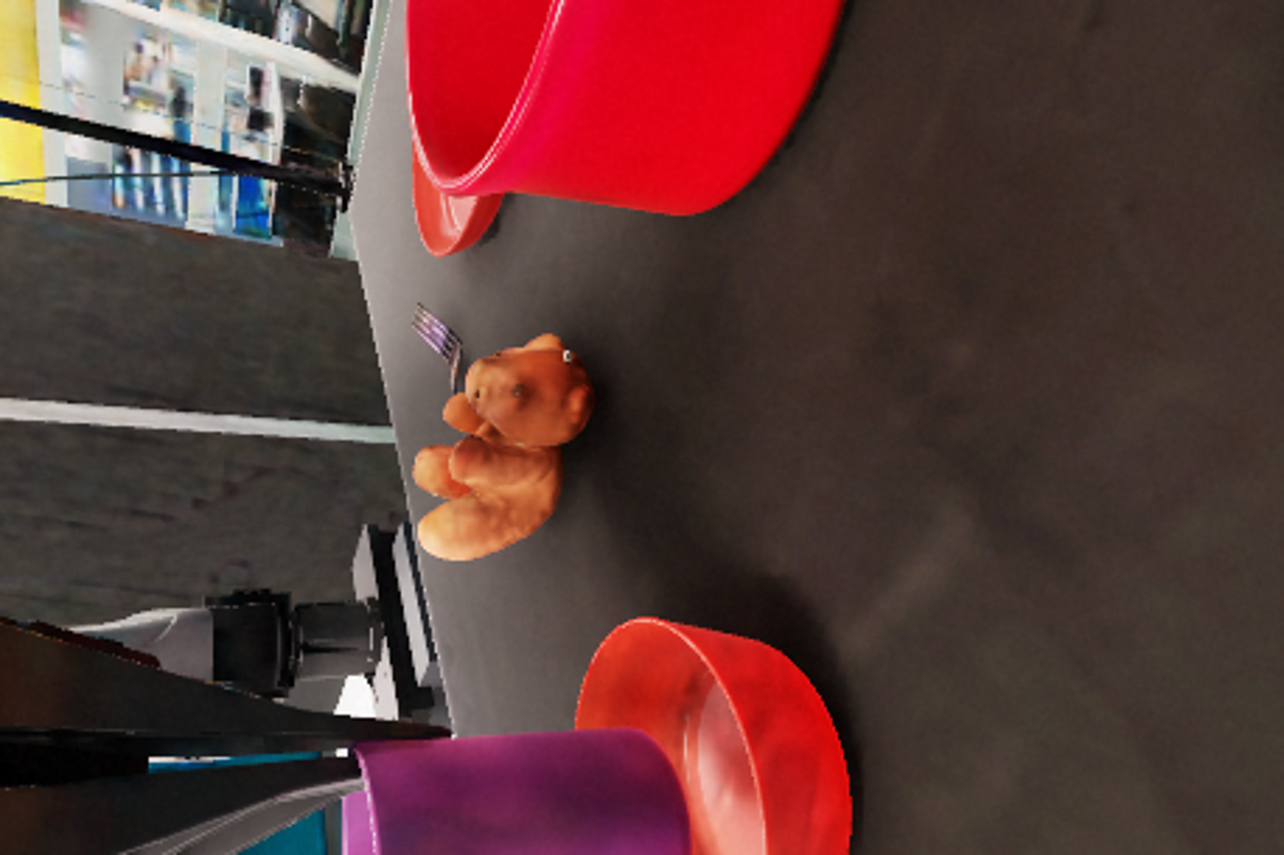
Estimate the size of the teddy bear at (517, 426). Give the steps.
Real span: about 11.7 cm
Edges: (443, 557), (563, 347)
Span in the image = sqrt((563 - 443)^2 + (557 - 347)^2) = 242 px
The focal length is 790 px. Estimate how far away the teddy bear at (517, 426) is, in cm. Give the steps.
Distance = focal length * real span / span in the image = 790 * 11.7 / 242 = 38.2 cm
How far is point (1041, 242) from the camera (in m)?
0.197
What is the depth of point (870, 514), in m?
0.241
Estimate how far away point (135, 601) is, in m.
1.657
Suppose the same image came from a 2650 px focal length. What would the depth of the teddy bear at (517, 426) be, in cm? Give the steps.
Distance = focal length * real span / span in the image = 2650 * 11.7 / 242 = 128.1 cm
